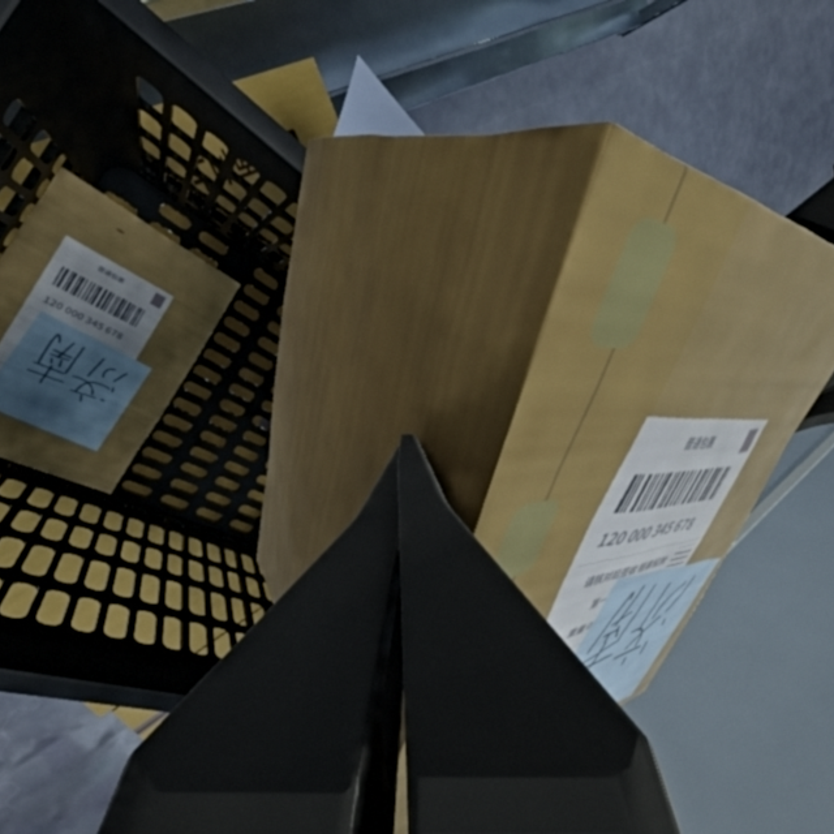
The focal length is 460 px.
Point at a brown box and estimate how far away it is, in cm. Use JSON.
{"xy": [76, 366], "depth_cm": 34.1}
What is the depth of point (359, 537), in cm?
6.8
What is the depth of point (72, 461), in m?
0.353
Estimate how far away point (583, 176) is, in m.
0.068
